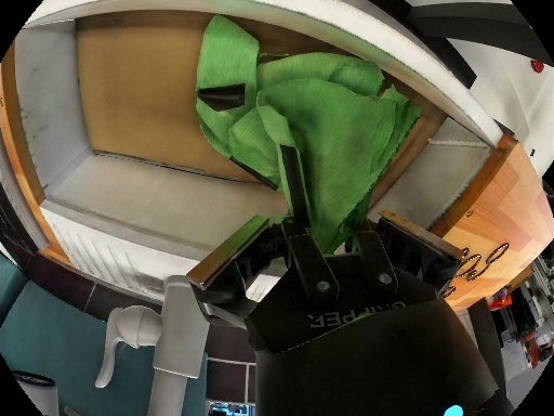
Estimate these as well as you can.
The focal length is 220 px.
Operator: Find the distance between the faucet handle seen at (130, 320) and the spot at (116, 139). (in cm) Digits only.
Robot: 17.0
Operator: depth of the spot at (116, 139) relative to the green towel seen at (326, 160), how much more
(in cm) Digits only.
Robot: 5.8
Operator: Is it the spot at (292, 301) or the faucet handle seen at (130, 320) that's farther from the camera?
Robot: faucet handle seen at (130, 320)
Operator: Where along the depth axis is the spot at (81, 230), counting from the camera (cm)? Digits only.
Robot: 12.3
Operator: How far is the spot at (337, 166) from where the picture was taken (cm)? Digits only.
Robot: 10.7
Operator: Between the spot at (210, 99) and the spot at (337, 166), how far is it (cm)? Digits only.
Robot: 9.6
